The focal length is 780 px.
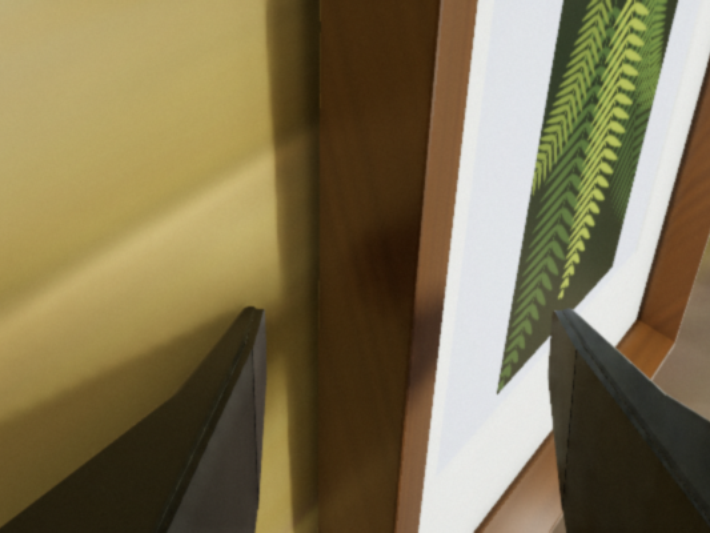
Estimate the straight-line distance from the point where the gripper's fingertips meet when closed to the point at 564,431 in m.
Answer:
0.024

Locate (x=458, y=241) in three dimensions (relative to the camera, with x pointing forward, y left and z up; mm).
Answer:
(156, -21, 5)

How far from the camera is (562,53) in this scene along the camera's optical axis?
0.167 metres

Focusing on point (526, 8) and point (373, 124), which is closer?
point (373, 124)

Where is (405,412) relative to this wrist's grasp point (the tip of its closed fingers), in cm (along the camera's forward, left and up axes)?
(0.4, 0.0, -0.4)

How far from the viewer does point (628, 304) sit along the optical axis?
318mm

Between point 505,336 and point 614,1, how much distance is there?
0.086m

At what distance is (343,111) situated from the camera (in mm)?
104

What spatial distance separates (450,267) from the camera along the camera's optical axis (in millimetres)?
158

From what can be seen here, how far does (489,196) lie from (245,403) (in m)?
0.083

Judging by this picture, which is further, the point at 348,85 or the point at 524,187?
the point at 524,187

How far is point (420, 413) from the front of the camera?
0.416ft

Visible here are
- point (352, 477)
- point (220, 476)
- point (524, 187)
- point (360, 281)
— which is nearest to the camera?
point (220, 476)

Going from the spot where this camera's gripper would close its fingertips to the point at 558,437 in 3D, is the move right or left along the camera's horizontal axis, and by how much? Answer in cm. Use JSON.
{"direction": "right", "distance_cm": 2.1}

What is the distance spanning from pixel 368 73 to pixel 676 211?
24.8cm

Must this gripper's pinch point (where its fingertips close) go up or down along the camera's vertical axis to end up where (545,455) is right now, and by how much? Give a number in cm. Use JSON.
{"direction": "down", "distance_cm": 4.8}

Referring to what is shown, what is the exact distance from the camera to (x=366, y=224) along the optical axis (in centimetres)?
11.1

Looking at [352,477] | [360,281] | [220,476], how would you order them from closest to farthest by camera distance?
1. [220,476]
2. [360,281]
3. [352,477]

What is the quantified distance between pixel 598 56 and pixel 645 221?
4.73 inches

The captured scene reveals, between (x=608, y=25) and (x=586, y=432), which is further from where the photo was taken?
(x=608, y=25)

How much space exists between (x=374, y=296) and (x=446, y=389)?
0.240ft

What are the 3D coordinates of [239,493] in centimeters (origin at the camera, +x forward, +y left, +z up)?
(9.6, 1.4, -2.8)

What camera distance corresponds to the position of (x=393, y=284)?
112 mm

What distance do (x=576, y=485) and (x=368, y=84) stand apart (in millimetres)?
59

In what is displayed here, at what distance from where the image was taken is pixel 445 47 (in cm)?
9.3

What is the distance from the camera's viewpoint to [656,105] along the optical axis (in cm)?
24.6

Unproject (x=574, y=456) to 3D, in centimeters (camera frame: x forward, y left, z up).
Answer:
(10.2, -2.9, -2.5)
